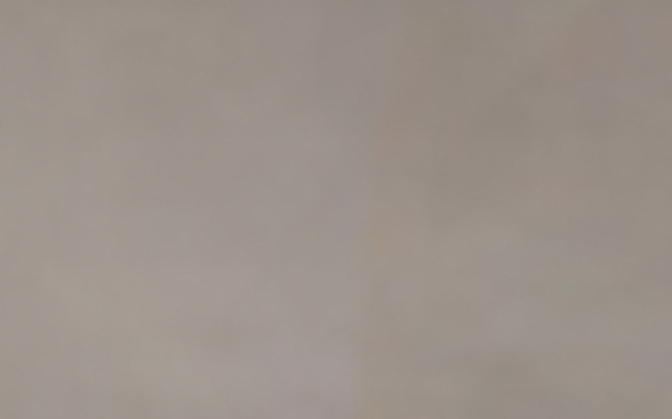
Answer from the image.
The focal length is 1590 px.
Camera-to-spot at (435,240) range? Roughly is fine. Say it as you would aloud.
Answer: ten centimetres
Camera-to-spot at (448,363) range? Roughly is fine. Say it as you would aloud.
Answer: ten centimetres
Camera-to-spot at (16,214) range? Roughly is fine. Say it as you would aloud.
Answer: ten centimetres
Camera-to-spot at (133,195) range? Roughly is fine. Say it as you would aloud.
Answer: ten centimetres
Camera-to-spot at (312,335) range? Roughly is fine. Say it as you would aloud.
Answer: ten centimetres
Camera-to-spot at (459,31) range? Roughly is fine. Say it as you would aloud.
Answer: nine centimetres
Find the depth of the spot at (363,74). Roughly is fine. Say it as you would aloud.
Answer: nine centimetres
